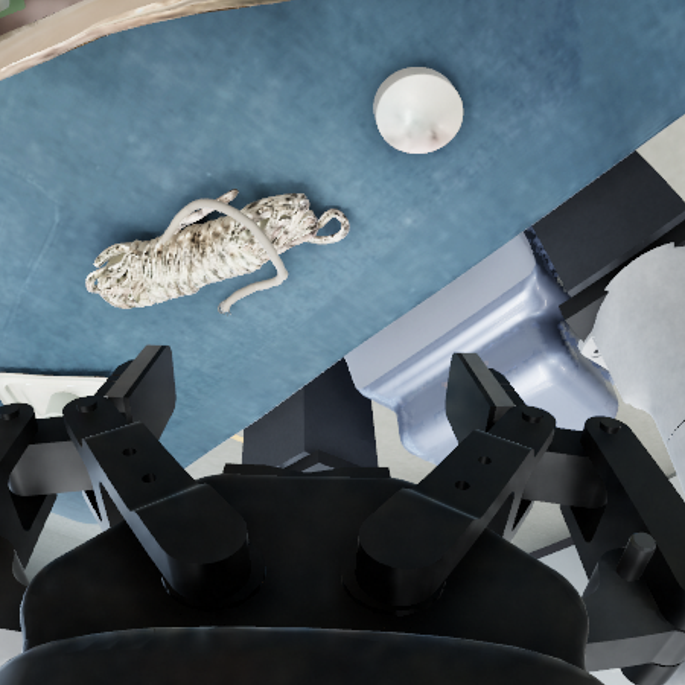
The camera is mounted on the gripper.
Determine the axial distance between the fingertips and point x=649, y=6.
13.5 cm along the approach axis.

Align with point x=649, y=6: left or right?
Confirmed: right.

